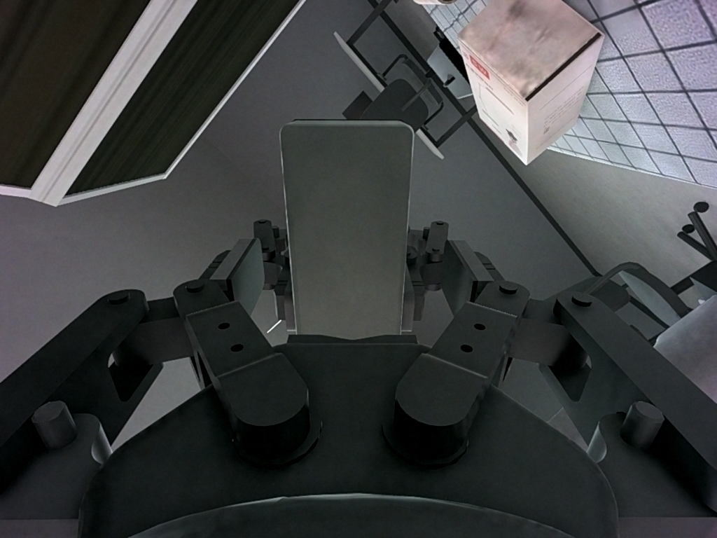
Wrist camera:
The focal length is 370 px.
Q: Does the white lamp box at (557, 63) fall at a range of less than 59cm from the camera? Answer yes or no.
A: yes
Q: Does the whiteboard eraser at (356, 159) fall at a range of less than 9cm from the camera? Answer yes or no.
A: no
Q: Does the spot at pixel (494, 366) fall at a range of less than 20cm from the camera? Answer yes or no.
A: yes
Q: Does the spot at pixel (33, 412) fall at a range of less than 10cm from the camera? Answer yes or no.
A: yes
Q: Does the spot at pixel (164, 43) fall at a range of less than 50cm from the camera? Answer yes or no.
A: no
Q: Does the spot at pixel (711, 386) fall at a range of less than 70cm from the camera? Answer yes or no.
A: yes
